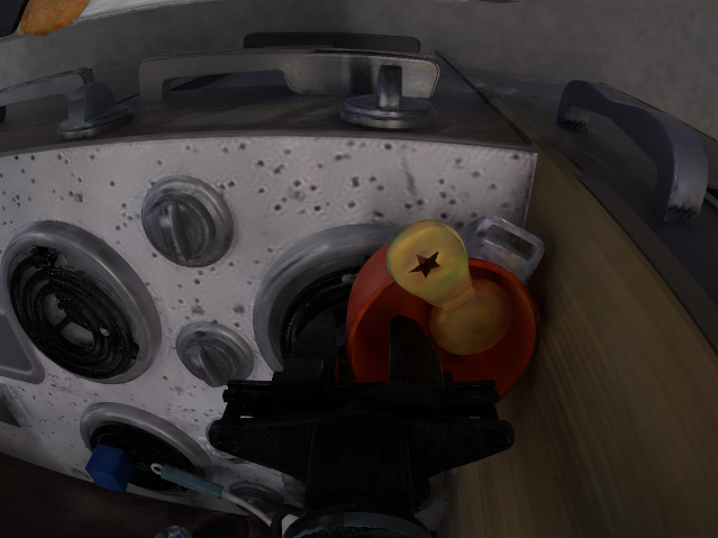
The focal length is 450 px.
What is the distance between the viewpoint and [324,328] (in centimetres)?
17.6

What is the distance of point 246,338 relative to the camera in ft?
0.888

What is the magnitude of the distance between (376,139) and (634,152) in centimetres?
20.8

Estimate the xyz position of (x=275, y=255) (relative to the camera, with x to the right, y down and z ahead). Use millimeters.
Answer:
(-44, -7, 236)

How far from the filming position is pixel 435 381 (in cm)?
14.5

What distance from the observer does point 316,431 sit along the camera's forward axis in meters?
0.126

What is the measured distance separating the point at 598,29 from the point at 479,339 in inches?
29.06

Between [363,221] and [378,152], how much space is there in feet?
0.121

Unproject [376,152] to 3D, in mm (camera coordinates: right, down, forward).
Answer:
(8, -54, 202)

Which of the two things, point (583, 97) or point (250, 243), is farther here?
point (583, 97)

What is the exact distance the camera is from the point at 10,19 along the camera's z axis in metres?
0.098

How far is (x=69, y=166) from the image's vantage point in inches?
8.42

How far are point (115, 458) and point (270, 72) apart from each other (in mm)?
457

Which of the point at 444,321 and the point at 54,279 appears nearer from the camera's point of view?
the point at 444,321

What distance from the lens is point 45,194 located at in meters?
0.224

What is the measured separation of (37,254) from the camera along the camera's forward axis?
228mm

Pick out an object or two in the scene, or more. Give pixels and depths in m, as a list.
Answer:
- stove knob [184, 238]: 0.218 m
- control knob [390, 88]: 0.224 m
- door handle [323, 70]: 0.304 m
